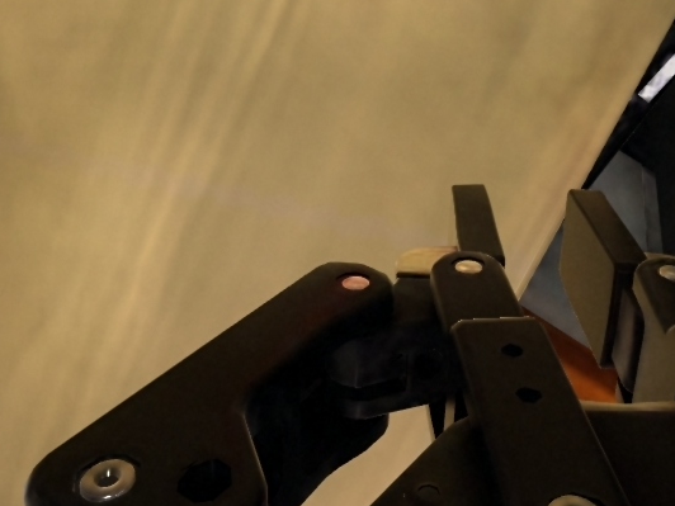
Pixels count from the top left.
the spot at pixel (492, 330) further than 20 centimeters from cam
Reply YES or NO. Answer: NO
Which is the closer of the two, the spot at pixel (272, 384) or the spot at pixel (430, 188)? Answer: The spot at pixel (272, 384)
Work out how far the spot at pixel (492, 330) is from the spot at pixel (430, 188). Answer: About 12.1 centimeters
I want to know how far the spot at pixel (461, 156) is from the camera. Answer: About 21.1 centimeters
